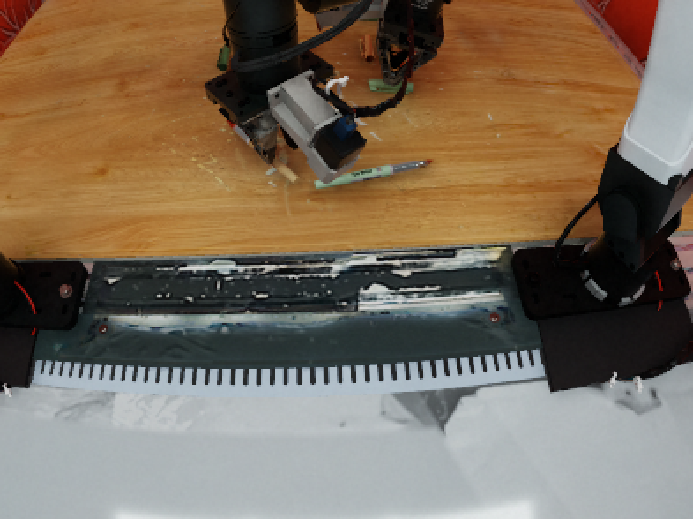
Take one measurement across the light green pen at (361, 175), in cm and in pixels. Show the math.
Actual span ~ 12.6 cm
Endpoints: (314, 184), (431, 162)
Span in pixels = sqrt((431 - 314)**2 + (184 - 162)**2) = 119 px
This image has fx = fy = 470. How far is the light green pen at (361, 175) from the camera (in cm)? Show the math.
Depth = focal length * actual span / span in pixels = 470 * 12.6 / 119 = 49.8 cm
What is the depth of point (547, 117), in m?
0.54
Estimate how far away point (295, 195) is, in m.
0.47
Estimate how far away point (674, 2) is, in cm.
21.0
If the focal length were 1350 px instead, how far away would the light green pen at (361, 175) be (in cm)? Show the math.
Depth = focal length * actual span / span in pixels = 1350 * 12.6 / 119 = 142.9 cm
